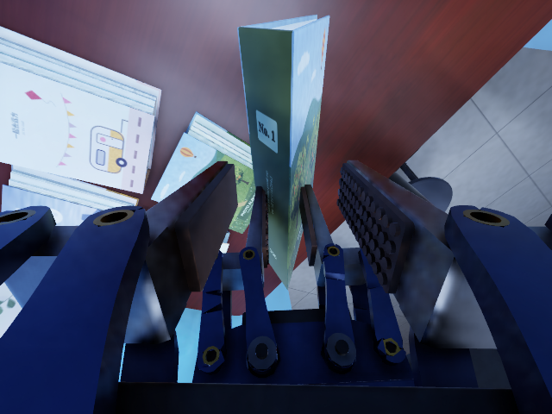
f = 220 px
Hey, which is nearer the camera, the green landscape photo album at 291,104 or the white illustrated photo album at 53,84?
Should be the green landscape photo album.
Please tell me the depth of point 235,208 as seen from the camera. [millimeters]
97 millimeters.
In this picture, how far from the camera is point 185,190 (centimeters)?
The depth is 6.5 centimeters.
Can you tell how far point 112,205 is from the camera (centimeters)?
Point 112,205 sits about 40.4 centimeters away.
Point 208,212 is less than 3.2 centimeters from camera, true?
No
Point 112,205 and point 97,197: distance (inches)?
Around 1.0 inches, point to point.
